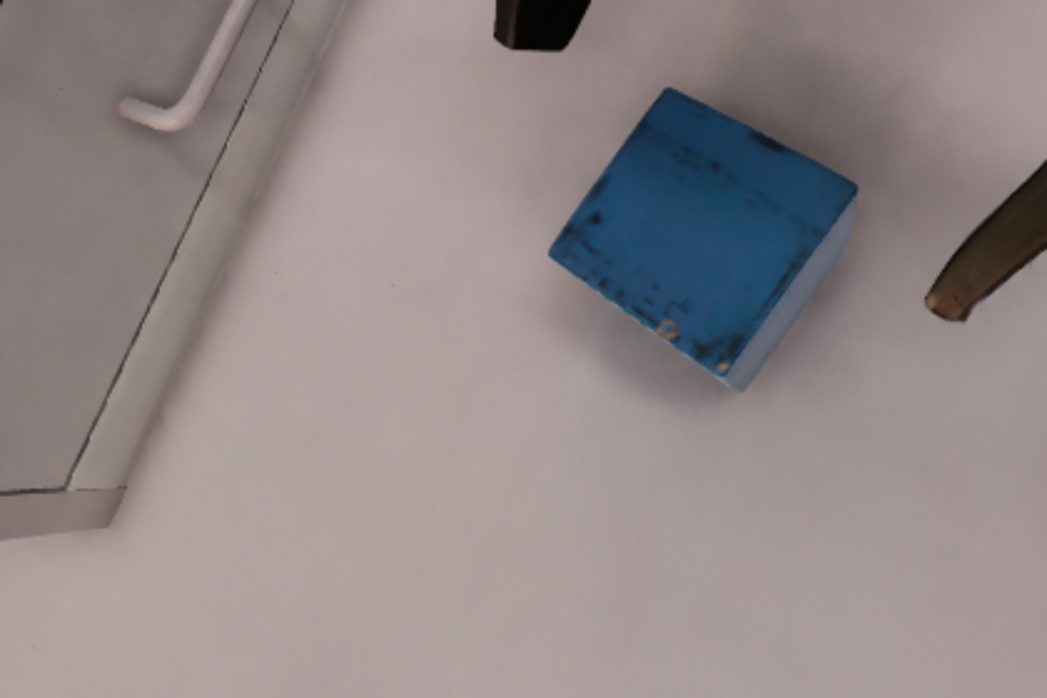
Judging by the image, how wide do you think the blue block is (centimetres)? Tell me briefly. Looks like 6.0 cm.
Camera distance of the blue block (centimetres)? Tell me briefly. I'd say 14.3 cm.
